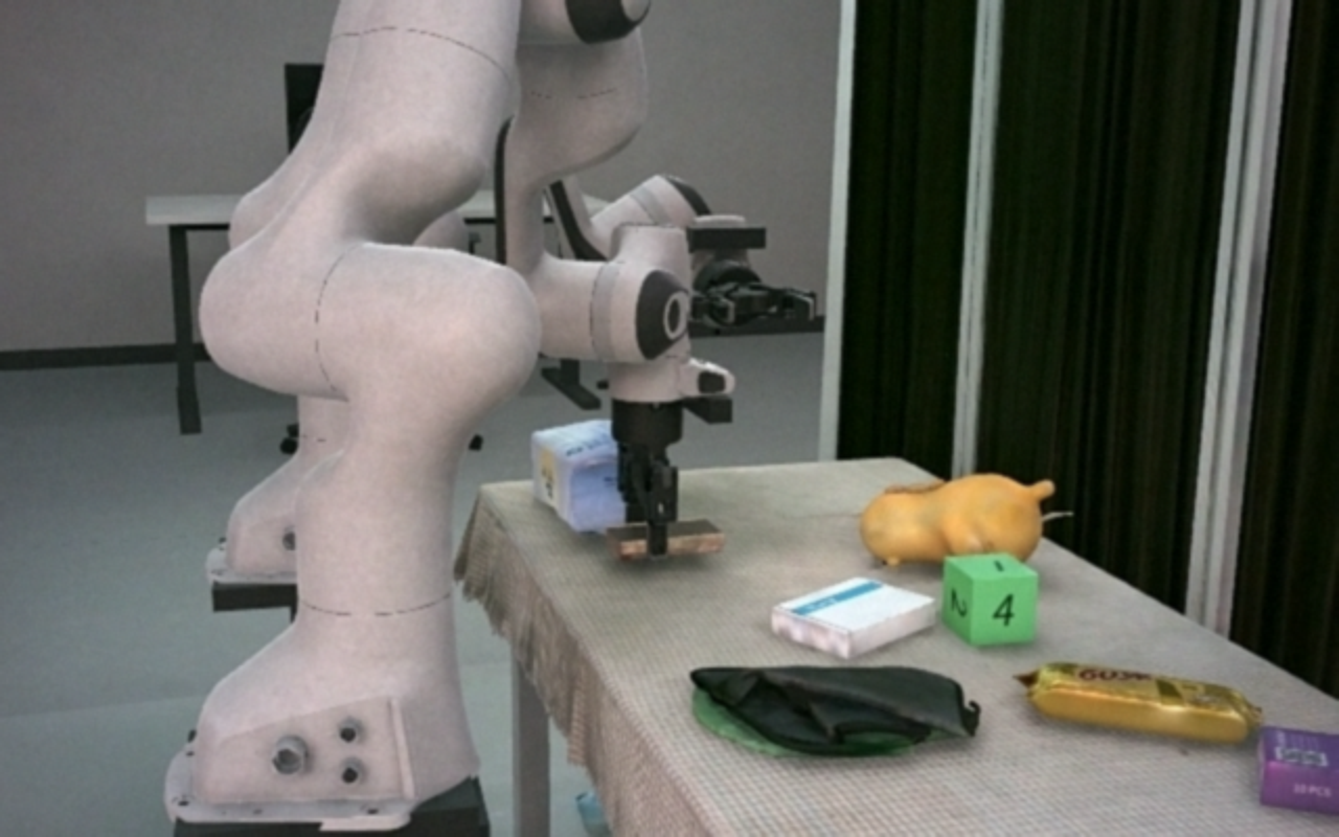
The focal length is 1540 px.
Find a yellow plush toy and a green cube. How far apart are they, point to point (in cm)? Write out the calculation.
Yellow plush toy: at (950, 528), depth ~ 159.8 cm
Green cube: at (973, 607), depth ~ 142.3 cm
Offset across the image ~ 6.2 cm
Depth offset = 159.8 - 142.3 = 17.5 cm
Total distance = sqrt(offset across the image**2 + depth offset**2) = sqrt(6.2**2 + 17.5**2) = 18.6 cm
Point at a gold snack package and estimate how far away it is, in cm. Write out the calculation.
Pixel: (1233, 718)
Edge pixels: (1021, 684), (1261, 719)
Apparent size = sqrt((1261 - 1021)**2 + (719 - 684)**2) = 243 px
Real size ~ 19.0 cm
Distance = focal length * real size / apparent size = 1540 * 19.0 / 243 = 120.4 cm
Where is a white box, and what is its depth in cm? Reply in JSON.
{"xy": [858, 605], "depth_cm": 146.2}
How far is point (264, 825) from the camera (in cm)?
104.3
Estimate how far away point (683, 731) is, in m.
1.246
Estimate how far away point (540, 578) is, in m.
1.610
